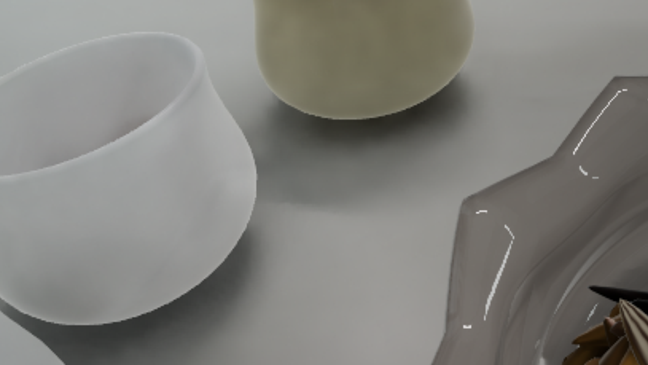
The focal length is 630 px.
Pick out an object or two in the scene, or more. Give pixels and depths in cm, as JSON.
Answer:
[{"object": "white cup", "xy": [80, 169], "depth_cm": 12.7}]

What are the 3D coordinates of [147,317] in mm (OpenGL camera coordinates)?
(-47, -36, -167)

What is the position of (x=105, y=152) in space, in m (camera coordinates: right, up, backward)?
(-0.045, 0.006, -0.128)

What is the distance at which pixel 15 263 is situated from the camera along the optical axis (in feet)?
0.458

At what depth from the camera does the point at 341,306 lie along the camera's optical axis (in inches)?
6.21

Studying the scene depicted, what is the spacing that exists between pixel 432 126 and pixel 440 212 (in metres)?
0.043

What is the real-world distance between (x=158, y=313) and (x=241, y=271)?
0.024m

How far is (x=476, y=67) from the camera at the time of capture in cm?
23.4

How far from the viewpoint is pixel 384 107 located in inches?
7.85

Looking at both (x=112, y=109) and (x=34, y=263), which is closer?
(x=34, y=263)

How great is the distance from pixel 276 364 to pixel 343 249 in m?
0.038

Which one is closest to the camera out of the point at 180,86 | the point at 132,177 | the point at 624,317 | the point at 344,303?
the point at 624,317

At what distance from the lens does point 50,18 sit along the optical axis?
0.384 m

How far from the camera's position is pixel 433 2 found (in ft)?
0.618

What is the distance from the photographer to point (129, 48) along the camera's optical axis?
7.04 inches

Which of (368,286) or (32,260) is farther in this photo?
(368,286)

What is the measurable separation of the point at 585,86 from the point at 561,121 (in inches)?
0.85

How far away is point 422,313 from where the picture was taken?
15.2cm
